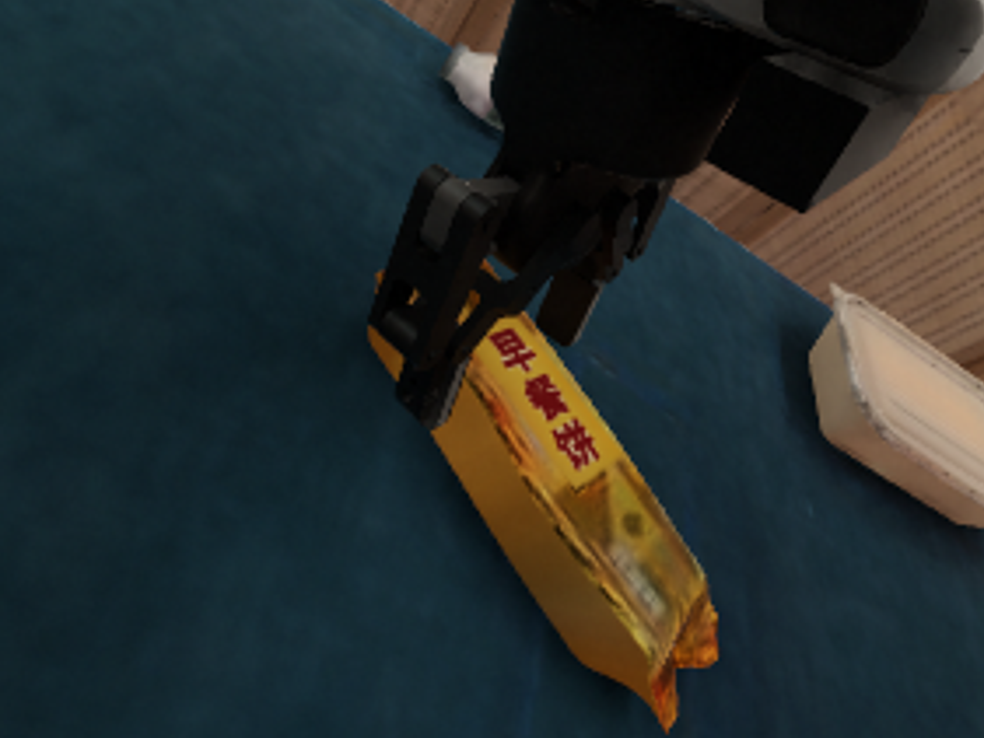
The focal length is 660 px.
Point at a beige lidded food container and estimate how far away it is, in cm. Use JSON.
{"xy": [845, 431], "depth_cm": 42.9}
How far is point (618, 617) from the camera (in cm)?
24.1
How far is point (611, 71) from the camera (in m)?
0.18
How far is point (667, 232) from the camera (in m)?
0.49
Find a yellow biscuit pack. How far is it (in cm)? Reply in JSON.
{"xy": [639, 613], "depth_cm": 24.2}
